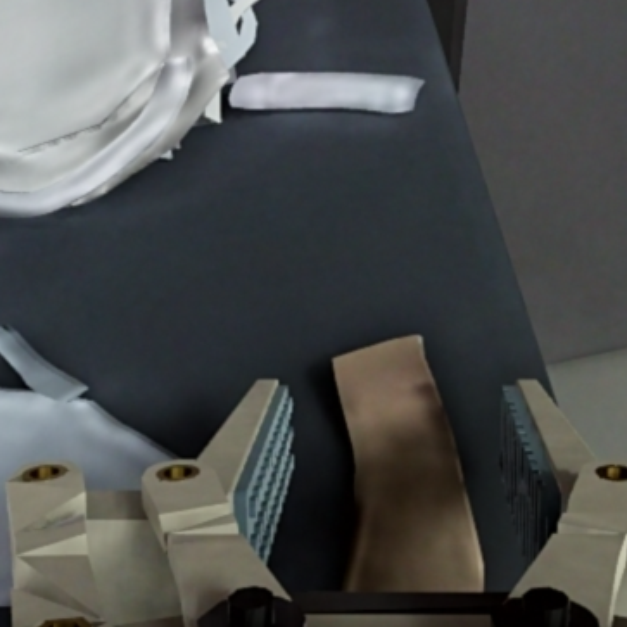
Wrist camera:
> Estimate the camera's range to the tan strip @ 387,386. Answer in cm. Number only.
21.3
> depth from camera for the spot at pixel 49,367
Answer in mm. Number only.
233
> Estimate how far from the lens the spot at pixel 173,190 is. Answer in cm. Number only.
25.3
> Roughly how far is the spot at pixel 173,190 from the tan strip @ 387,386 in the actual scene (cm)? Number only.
8.2
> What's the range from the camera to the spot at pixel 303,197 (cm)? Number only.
25.0
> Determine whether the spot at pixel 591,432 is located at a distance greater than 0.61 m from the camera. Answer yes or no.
Yes.
